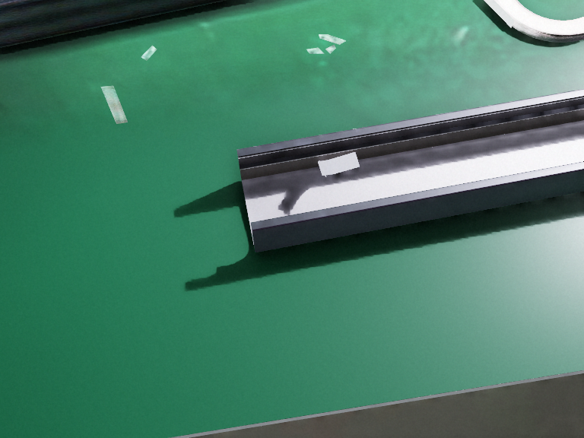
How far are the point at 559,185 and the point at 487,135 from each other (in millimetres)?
64

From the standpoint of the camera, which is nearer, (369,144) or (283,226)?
(283,226)

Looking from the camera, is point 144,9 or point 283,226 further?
point 144,9

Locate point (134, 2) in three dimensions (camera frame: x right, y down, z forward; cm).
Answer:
(-11.8, -16.2, 51.2)

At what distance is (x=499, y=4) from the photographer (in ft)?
1.74

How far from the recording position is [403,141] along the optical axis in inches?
18.43

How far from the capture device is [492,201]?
1.513 ft

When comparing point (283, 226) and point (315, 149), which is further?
point (315, 149)

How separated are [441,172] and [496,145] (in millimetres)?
46

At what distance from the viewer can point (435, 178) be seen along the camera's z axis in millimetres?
483

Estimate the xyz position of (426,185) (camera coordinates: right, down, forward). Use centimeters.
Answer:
(9.5, -2.3, 48.1)

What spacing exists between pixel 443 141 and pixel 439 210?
0.198ft

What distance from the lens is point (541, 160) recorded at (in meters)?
0.49

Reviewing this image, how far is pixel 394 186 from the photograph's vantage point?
1.576ft

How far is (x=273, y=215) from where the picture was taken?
47.2cm

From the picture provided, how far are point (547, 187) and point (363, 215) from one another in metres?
0.13

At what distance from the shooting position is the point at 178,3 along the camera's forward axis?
1.723 feet
